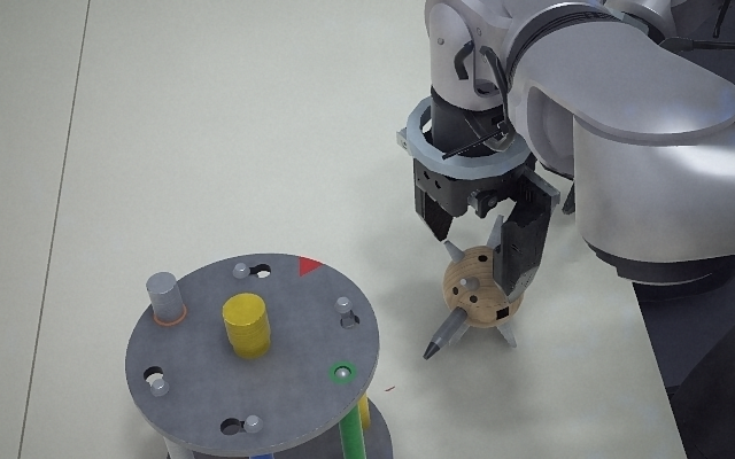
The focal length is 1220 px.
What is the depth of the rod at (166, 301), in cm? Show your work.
True size ≈ 2.8 cm
Opposite edges: (158, 273), (172, 322)
Size in pixels = √((172 - 158)² + (322 - 273)²) = 51 px
Depth = focal length × true size / size in pixels = 1220 × 2.8 / 51 = 67.0 cm
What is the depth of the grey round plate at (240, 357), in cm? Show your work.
True size ≈ 13.3 cm
Opposite edges: (128, 386), (377, 323)
Size in pixels = √((377 - 128)² + (386 - 323)²) = 257 px
Depth = focal length × true size / size in pixels = 1220 × 13.3 / 257 = 63.1 cm
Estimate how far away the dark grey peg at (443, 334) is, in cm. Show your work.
True size ≈ 4.1 cm
Opposite edges: (424, 359), (463, 309)
Size in pixels = √((463 - 424)² + (359 - 309)²) = 63 px
Depth = focal length × true size / size in pixels = 1220 × 4.1 / 63 = 79.4 cm
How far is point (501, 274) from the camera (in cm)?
69.6
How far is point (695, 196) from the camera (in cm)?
43.0
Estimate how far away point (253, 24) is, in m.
1.055
